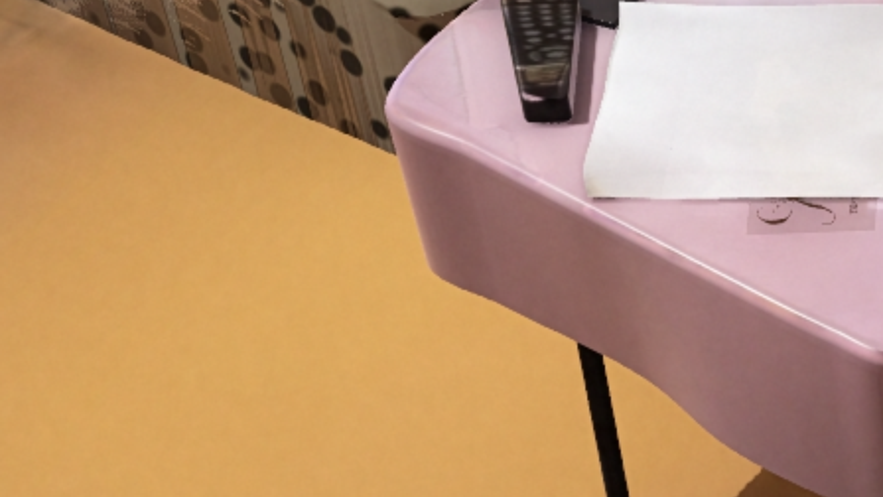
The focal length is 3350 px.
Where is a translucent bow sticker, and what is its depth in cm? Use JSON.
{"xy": [809, 212], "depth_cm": 337.5}
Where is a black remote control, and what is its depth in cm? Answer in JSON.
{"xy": [543, 54], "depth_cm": 359.2}
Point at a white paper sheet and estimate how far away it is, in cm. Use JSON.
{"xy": [698, 91], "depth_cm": 355.5}
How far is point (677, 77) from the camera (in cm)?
357.8
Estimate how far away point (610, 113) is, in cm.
354.1
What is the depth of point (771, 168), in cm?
343.4
